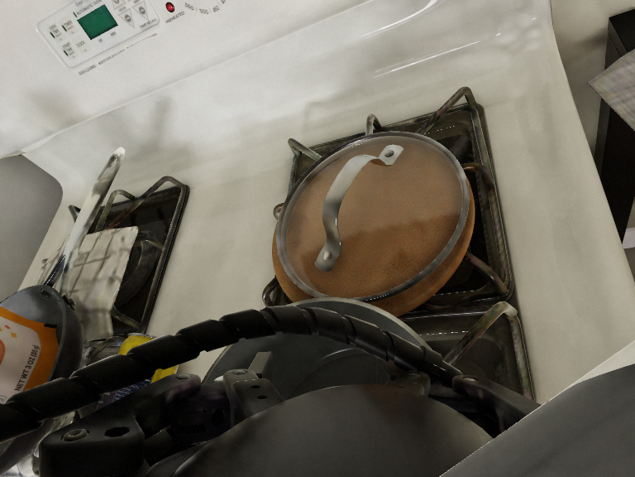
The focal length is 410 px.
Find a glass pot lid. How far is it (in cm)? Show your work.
Location: (374, 243)
Endpoints: (287, 274), (457, 160)
Size in pixels = √((457 - 287)² + (274 - 160)²) = 205 px
Real size ≈ 16.5 cm
Distance = focal length × real size / size in pixels = 410 × 16.5 / 205 = 33.0 cm
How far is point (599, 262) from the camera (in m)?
0.286
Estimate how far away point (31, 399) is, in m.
0.112
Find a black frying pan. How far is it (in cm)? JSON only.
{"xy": [51, 308], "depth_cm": 48.4}
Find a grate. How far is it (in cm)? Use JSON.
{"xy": [520, 354], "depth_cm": 28.6}
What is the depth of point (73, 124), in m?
0.545
